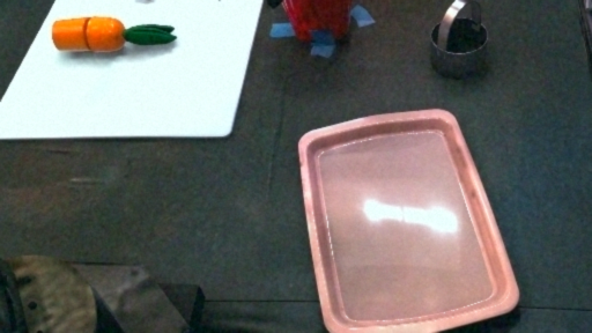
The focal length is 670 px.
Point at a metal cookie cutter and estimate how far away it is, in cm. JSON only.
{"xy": [439, 39], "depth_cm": 65.2}
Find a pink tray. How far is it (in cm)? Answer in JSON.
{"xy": [408, 253], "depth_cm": 55.3}
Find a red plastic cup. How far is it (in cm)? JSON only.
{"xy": [311, 19], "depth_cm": 70.3}
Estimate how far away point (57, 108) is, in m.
0.730
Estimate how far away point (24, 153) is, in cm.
69.9
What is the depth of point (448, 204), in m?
0.580
